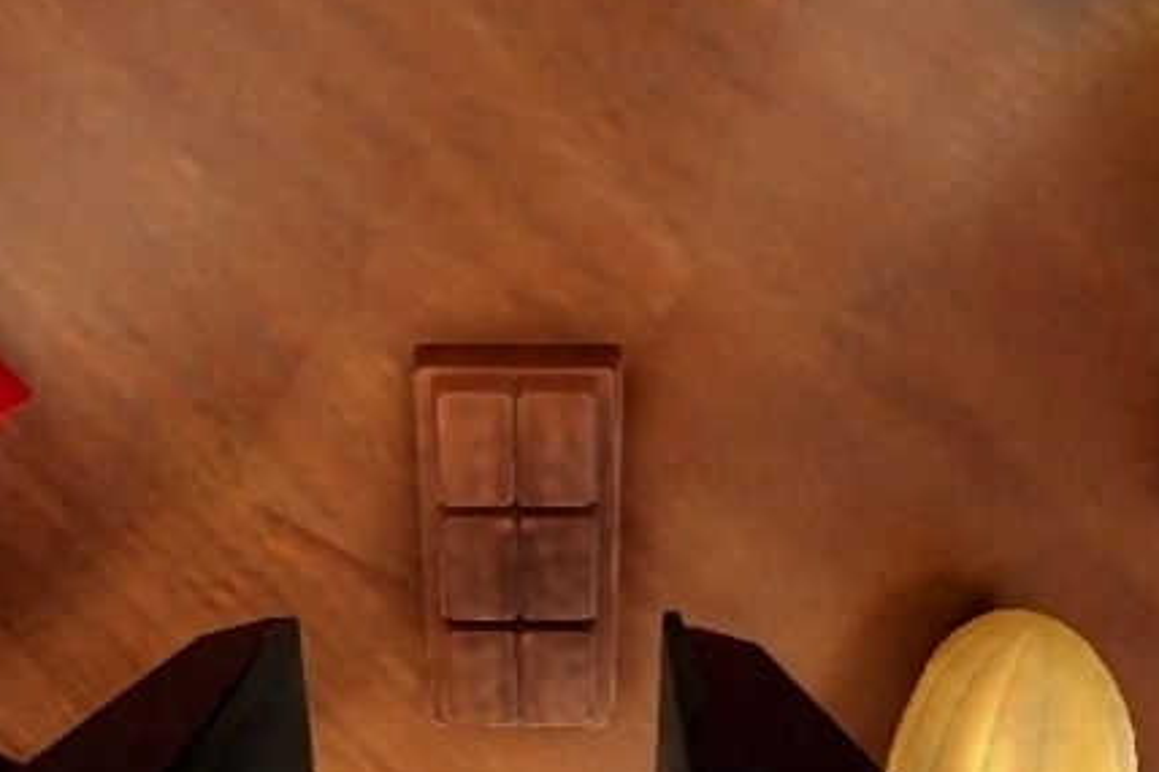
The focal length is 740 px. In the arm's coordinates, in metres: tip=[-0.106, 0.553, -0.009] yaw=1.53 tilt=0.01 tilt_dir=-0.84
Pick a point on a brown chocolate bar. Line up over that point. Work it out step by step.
Brown chocolate bar: pixel (542, 510)
Where the gripper would land: (501, 571)
Gap right in the picture ≈ 0.007 m
Gap up in the picture ≈ 0.010 m
Picture right, in the arm's axes = (cos(yaw), sin(yaw)) = (cos(1.53), sin(1.53)) = (0.041, 0.999)
Picture up, in the arm's axes = (-sin(yaw), cos(yaw)) = (-0.999, 0.041)
Move = gap right × picture right + gap up × picture up = 0.007 × (0.041, 0.999) + 0.010 × (-0.999, 0.041) = (-0.010, 0.007) m
Target = tip + move = (-0.106, 0.553) + (-0.010, 0.007) = (-0.116, 0.560) m
Length of the move = √((-0.010)² + 0.007²) = 0.012 m
Lined up to begin with (within 0.02 m)? 0.012 < 0.02, so yes
